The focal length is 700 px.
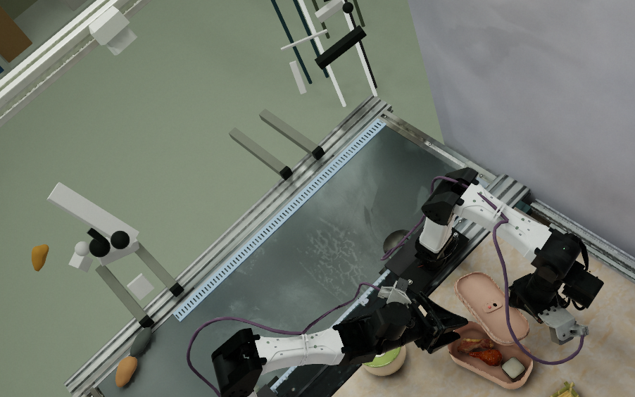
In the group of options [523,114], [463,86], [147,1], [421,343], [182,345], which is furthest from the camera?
[182,345]

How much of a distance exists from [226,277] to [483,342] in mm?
742

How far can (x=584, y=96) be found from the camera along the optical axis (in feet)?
4.548

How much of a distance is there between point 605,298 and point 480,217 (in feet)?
1.577

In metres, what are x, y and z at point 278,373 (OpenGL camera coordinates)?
(-0.099, -0.445, -1.778)

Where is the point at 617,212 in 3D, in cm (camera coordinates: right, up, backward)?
(68.2, -3.3, -161.0)

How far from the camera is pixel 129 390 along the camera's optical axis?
1884 mm

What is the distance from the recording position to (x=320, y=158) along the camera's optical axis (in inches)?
83.59

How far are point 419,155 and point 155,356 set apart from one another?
0.930 meters

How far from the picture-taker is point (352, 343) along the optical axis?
4.603 ft

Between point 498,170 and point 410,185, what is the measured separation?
0.790ft

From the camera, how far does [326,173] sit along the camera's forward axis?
2.089 metres

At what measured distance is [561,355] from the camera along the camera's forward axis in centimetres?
158.8

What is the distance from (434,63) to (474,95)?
0.426ft

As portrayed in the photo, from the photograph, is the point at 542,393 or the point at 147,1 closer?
the point at 147,1

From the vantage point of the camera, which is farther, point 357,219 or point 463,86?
point 357,219

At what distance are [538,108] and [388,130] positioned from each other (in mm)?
626

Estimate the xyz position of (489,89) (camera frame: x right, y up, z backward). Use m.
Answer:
(0.399, 0.253, -1.642)

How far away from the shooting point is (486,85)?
1.640m

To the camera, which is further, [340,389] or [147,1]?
[340,389]

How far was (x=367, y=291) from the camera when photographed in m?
1.822

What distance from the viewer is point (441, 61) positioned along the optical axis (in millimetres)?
1723

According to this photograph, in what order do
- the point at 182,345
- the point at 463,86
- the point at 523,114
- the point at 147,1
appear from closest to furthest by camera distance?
1. the point at 147,1
2. the point at 523,114
3. the point at 463,86
4. the point at 182,345
